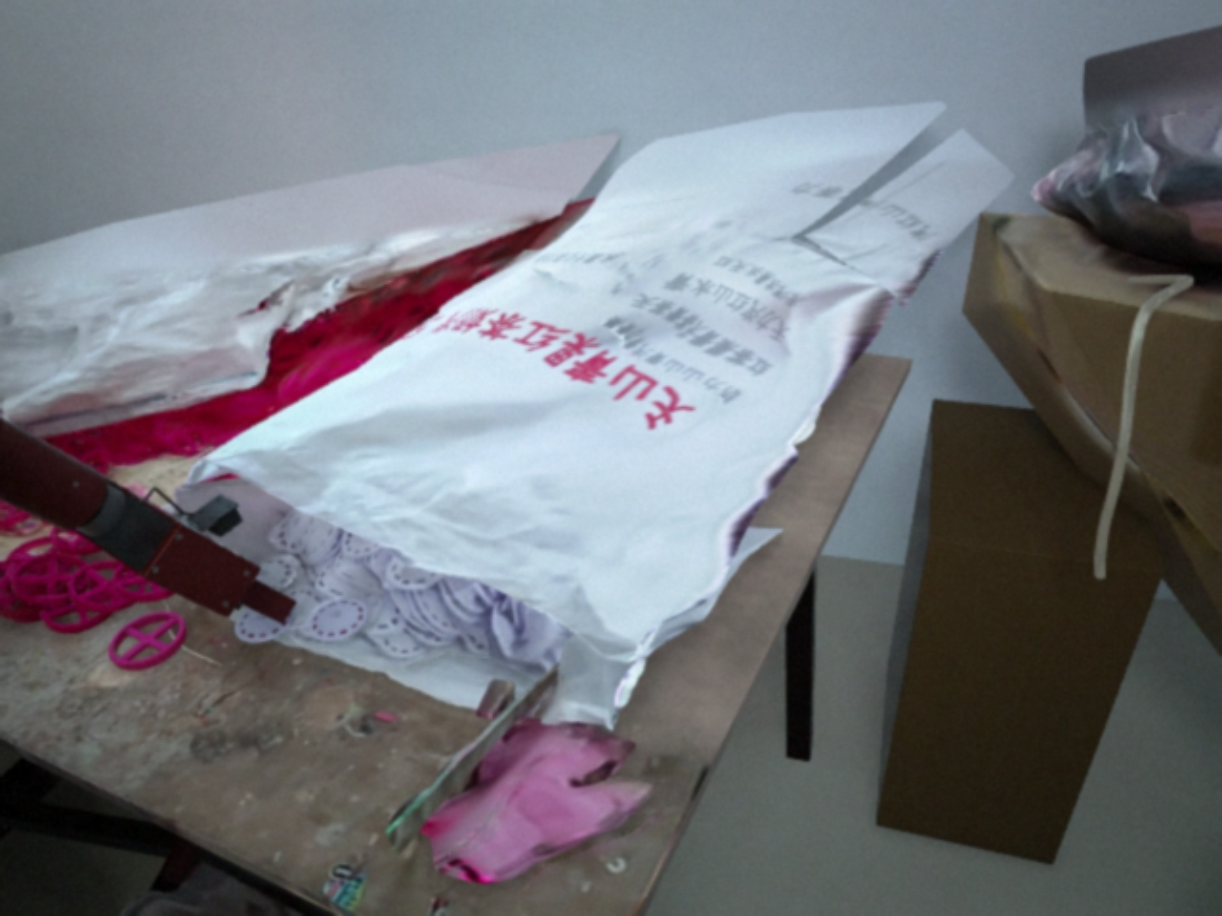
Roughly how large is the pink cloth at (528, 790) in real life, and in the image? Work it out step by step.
Actual span ≈ 15.4 cm
Opposite edges: (431, 839), (631, 741)
Span in the image = √((631 - 431)² + (839 - 741)²) = 223 px
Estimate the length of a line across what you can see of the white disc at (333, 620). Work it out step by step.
Actual span ≈ 5.2 cm
Opposite edges: (309, 620), (366, 620)
Span in the image = 366 - 309 = 57 px
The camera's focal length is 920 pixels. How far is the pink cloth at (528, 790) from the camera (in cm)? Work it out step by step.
Depth = focal length · actual span / span in the image = 920 · 15.4 / 223 = 63.5 cm
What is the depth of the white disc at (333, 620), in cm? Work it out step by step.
Depth = focal length · actual span / span in the image = 920 · 5.2 / 57 = 83.9 cm
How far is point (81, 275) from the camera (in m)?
1.043
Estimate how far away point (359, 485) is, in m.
0.764
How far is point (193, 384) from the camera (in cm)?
105.4
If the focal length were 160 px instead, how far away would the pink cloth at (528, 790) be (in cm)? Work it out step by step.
Depth = focal length · actual span / span in the image = 160 · 15.4 / 223 = 11.0 cm
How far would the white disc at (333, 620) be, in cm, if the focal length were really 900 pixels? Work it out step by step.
Depth = focal length · actual span / span in the image = 900 · 5.2 / 57 = 82.1 cm
